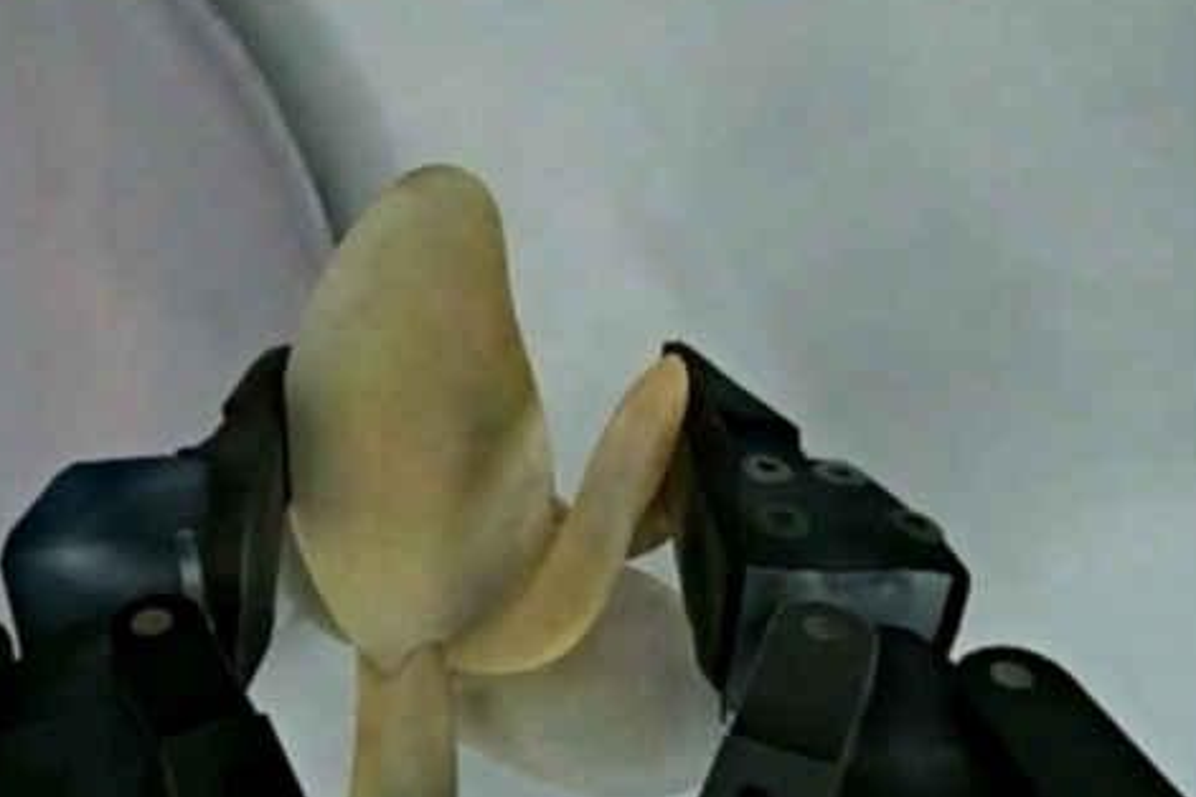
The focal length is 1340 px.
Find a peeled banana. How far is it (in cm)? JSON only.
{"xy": [453, 585], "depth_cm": 19.4}
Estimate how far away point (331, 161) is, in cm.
29.5
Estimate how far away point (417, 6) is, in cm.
28.1
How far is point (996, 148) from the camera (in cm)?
29.2
